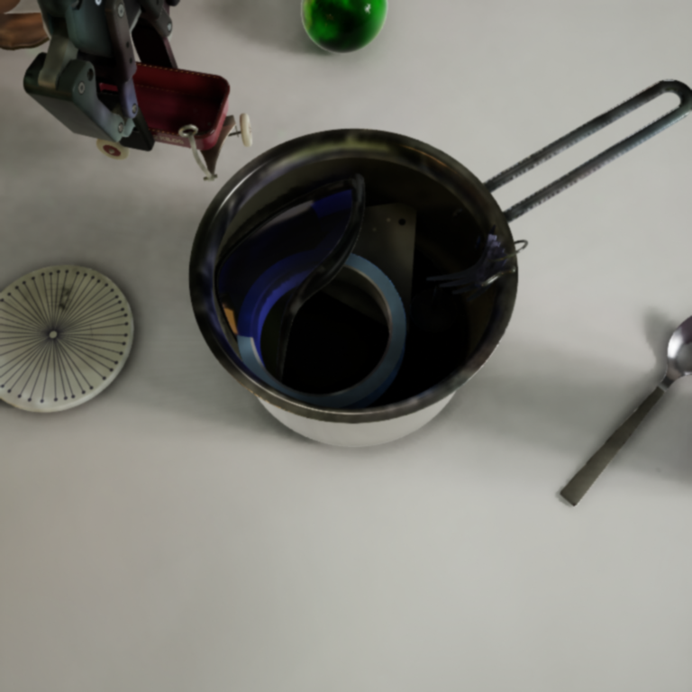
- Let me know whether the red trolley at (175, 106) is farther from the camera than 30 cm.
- Yes.
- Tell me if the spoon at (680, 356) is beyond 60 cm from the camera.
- No.
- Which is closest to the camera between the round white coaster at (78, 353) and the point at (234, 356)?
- The point at (234, 356) is in front.
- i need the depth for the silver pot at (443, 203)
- That's 40.8 cm.
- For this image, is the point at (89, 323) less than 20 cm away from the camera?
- No.
